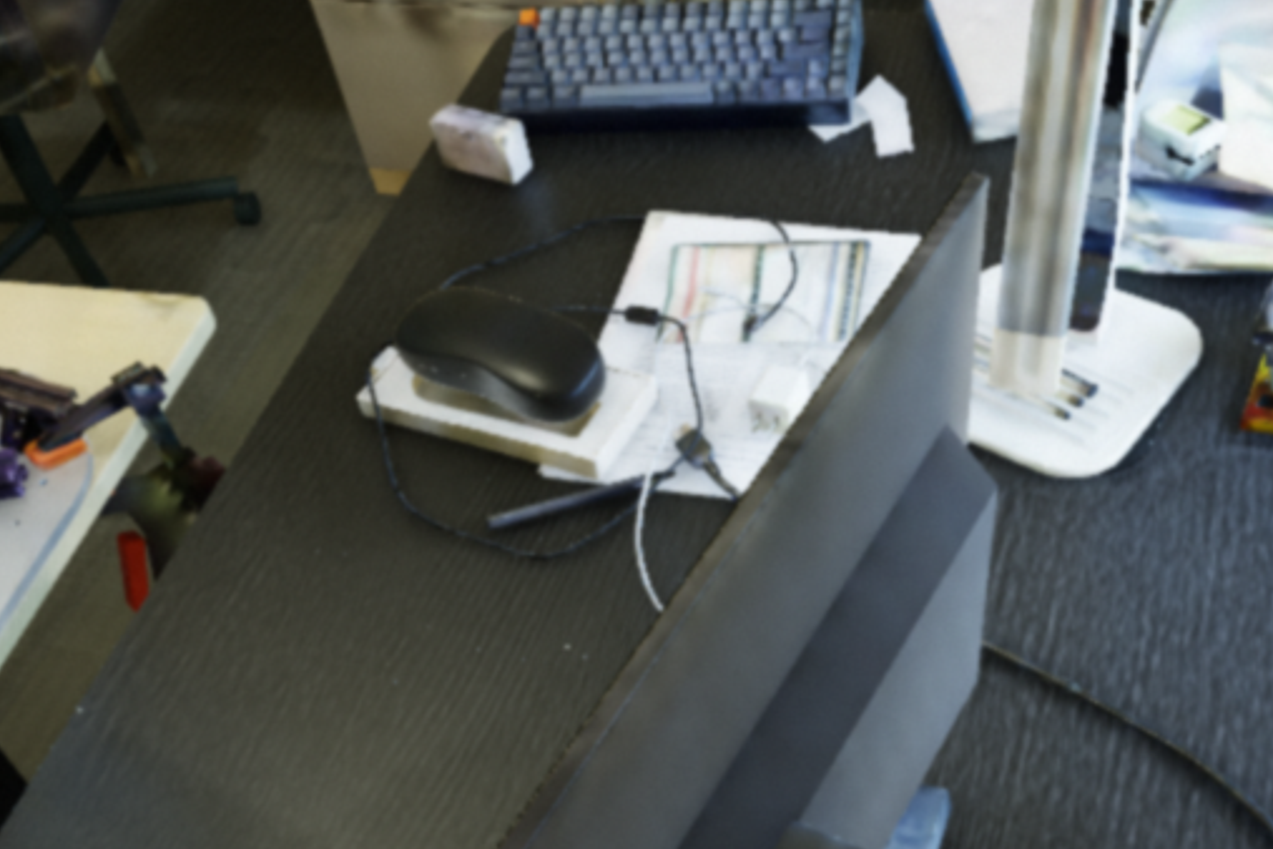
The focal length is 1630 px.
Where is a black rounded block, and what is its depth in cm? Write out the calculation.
Location: (480, 355)
Opposite edges: (485, 396), (521, 301)
Size in the image = √((521 − 485)² + (396 − 301)²) = 102 px
True size ≈ 7.4 cm
Depth = focal length × true size / size in the image = 1630 × 7.4 / 102 = 118.3 cm
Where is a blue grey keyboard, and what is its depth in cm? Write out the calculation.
Location: (746, 38)
Opposite edges: (505, 72), (860, 59)
Size in the image = √((860 − 505)² + (72 − 59)²) = 355 px
True size ≈ 30.6 cm
Depth = focal length × true size / size in the image = 1630 × 30.6 / 355 = 140.5 cm
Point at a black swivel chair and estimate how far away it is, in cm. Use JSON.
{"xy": [38, 61], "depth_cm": 205.7}
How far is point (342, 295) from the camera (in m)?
1.31
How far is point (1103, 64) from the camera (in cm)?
88.4
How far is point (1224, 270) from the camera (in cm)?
114.9
